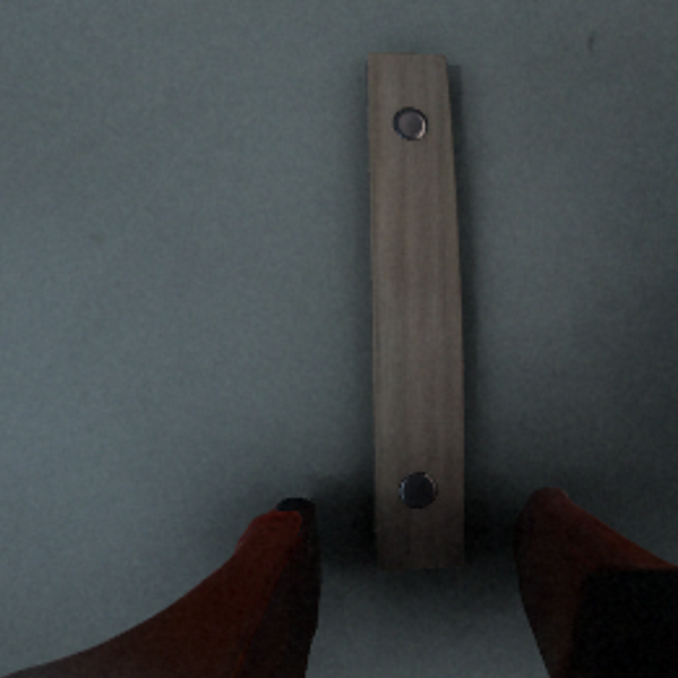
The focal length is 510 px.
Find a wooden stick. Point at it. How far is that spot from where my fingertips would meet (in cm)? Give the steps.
Where the fingertips would meet: at (420, 538), depth ≈ 8.9 cm
Wooden stick: at (402, 316), depth ≈ 9.7 cm
Forward = object depth - fingertip depth = 9.7 - 8.9 = 0.8 cm
Right of the fingertips ≈ -0.3 cm
Down from the fingertips ≈ -4.3 cm
Distance = √(forward² + right² + down²) = √(0.8² + (-0.3)² + (-4.3)²) = 4.4 cm
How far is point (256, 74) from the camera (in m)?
0.11
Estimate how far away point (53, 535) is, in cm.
9.2
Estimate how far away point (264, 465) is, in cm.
9.8
